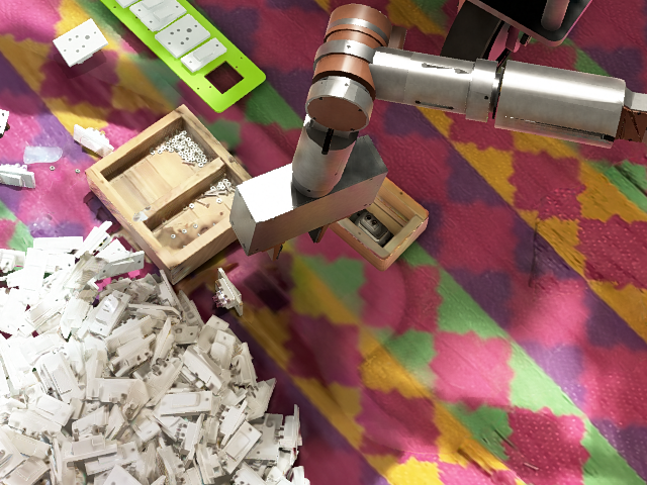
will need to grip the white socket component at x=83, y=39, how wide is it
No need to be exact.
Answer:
Side to side, the width of the white socket component at x=83, y=39 is about 6 cm.
